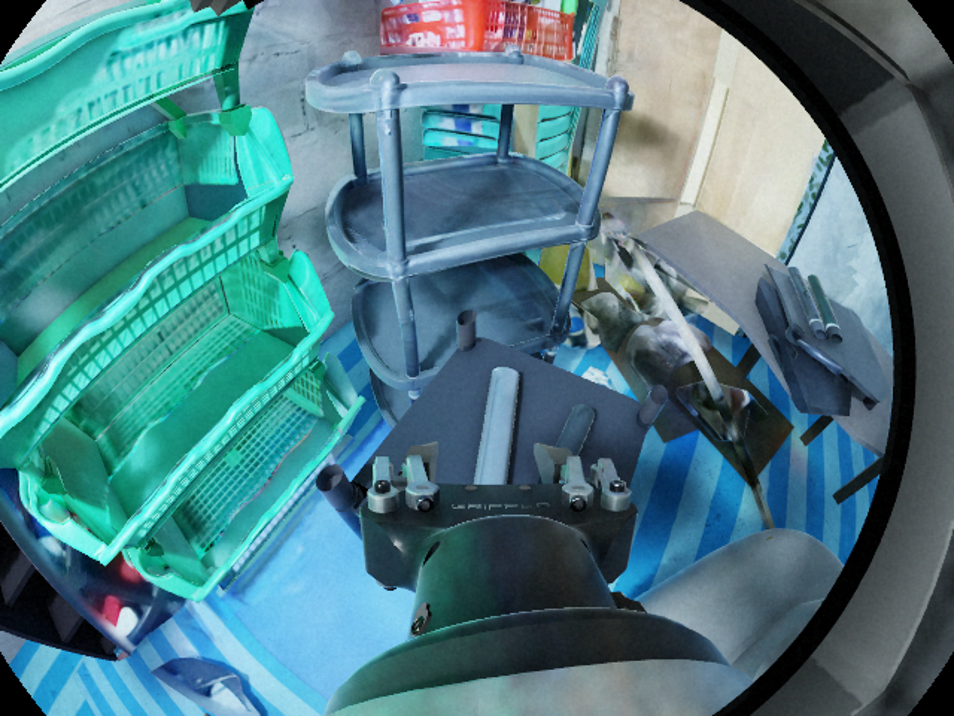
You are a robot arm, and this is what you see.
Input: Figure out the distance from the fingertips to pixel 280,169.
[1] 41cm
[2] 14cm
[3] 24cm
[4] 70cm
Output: [1] 41cm
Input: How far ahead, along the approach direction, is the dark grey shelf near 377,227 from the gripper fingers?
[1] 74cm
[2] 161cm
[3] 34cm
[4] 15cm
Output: [3] 34cm
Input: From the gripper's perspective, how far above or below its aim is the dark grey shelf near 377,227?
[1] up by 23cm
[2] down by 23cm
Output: [1] up by 23cm
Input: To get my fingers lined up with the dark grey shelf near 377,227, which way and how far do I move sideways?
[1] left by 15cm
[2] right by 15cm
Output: [1] left by 15cm
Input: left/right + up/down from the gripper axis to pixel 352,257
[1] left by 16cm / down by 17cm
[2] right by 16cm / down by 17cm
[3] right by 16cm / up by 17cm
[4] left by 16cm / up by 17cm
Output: [4] left by 16cm / up by 17cm
